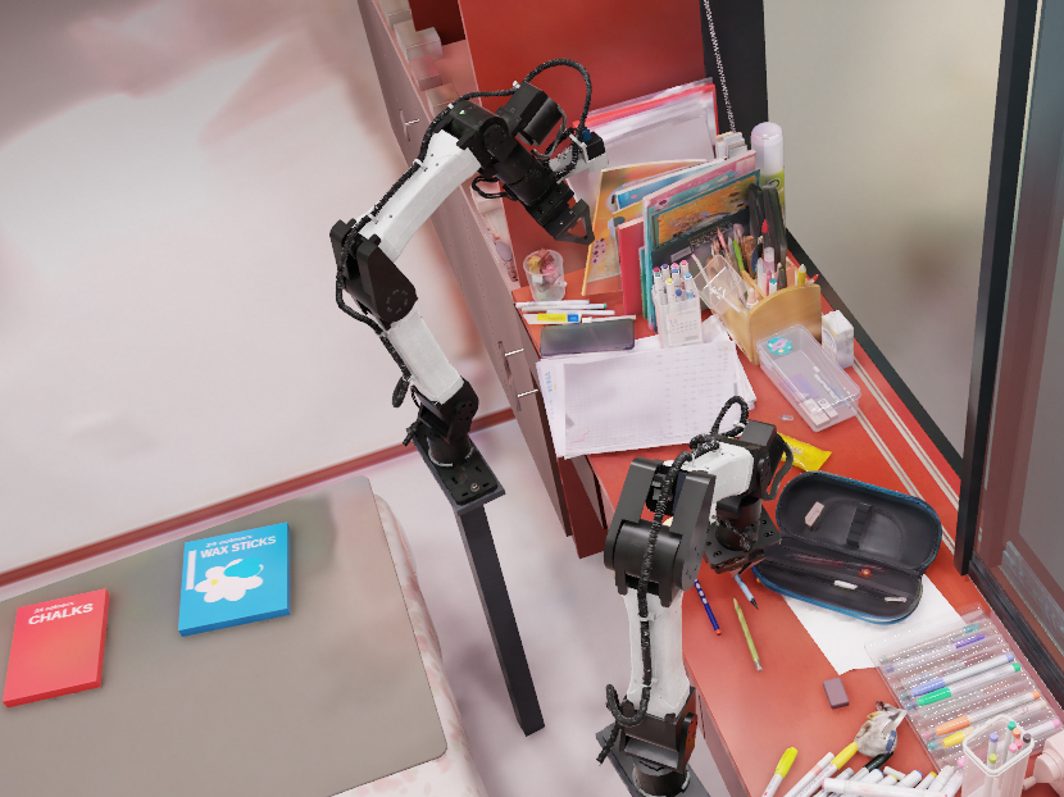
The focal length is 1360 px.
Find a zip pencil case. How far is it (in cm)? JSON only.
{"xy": [827, 528], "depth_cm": 191.0}
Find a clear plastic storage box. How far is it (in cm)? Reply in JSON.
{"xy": [810, 387], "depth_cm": 205.6}
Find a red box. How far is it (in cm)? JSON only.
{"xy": [71, 650], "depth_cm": 232.6}
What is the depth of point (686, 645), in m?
1.819
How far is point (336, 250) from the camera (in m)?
1.809
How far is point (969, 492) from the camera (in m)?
1.719
